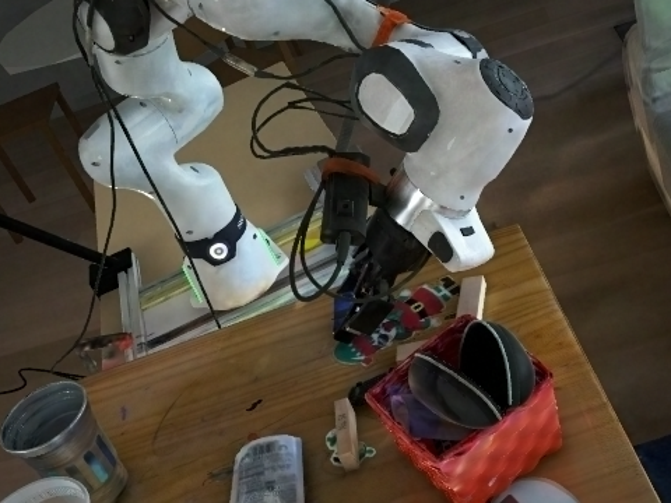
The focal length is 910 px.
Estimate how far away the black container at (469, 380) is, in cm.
76.5
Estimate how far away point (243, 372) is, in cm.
106.8
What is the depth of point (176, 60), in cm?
131.1
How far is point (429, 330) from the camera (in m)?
1.01
